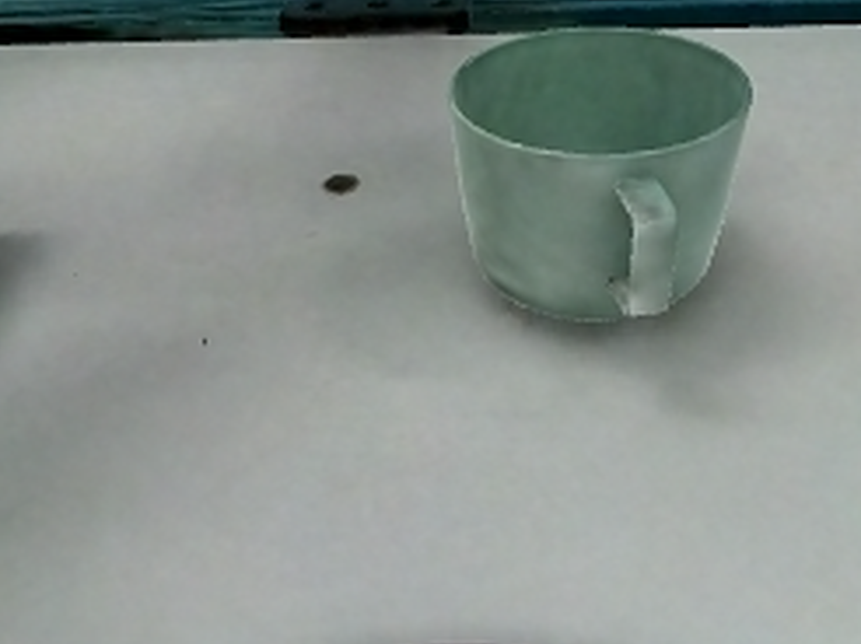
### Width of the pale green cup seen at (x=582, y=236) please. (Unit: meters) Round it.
~0.11 meters

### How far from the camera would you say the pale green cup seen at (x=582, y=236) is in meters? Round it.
~0.37 meters

